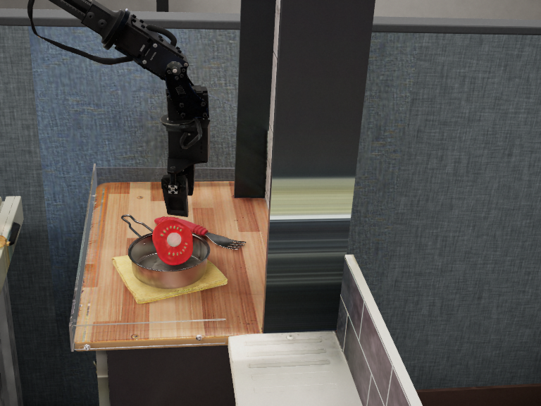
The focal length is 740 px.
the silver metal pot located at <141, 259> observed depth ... 36.8 inches
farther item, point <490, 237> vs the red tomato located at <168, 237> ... Point <490, 237>
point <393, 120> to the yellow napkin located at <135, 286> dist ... 22.1 inches
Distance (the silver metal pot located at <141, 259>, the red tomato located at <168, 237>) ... 1.9 inches
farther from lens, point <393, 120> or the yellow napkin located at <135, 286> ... Point <393, 120>
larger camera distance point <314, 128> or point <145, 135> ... Point <145, 135>
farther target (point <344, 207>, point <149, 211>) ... Point <149, 211>
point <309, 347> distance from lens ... 31.6 inches
